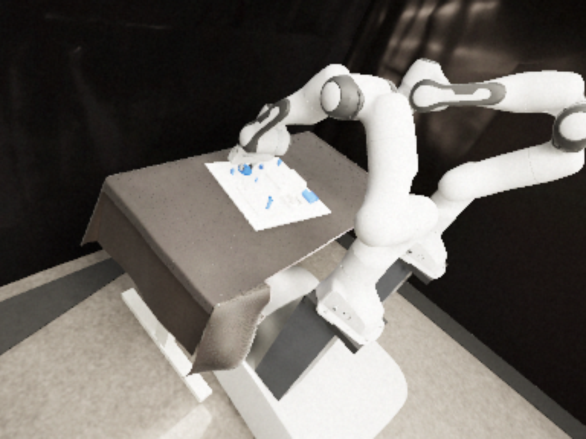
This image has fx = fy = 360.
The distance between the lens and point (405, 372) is 2.04 m.
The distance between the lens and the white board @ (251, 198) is 1.31 m.
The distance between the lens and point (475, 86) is 1.08 m.
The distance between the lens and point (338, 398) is 1.43 m.
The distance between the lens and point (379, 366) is 1.62 m.
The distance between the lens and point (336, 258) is 2.55 m.
